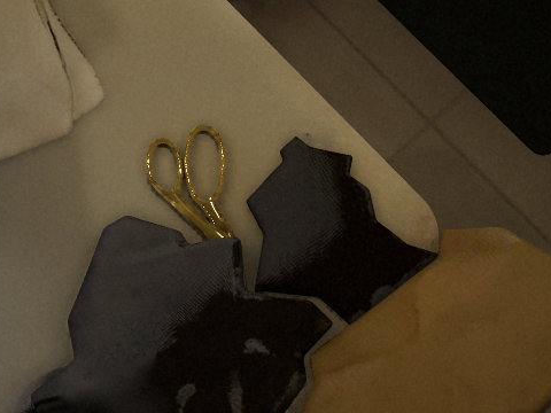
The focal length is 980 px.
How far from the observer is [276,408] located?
0.689 meters

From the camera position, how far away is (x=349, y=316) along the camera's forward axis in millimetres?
713

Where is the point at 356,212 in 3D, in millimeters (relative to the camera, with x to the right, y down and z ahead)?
(60, 5, 728)

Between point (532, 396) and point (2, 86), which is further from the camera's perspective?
point (2, 86)

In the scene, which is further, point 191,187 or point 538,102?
point 538,102

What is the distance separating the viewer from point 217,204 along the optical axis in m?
0.733

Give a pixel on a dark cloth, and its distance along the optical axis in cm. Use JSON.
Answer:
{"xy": [321, 209], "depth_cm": 73.0}

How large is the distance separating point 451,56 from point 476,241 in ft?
2.871

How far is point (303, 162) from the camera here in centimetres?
73.7

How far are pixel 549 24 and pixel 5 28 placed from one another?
103.2 cm

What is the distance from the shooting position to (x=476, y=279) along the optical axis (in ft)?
2.311

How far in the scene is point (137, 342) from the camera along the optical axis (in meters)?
0.703

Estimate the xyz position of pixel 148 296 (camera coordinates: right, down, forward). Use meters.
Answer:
(-0.092, 0.065, 0.709)

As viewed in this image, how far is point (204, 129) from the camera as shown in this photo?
0.745 m

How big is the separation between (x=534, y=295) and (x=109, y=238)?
31.1 cm

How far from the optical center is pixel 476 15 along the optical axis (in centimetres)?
155.0

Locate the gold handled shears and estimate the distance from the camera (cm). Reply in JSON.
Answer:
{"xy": [218, 227], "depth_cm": 72.8}

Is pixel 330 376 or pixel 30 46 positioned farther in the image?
pixel 30 46

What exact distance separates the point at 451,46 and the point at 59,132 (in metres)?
0.929
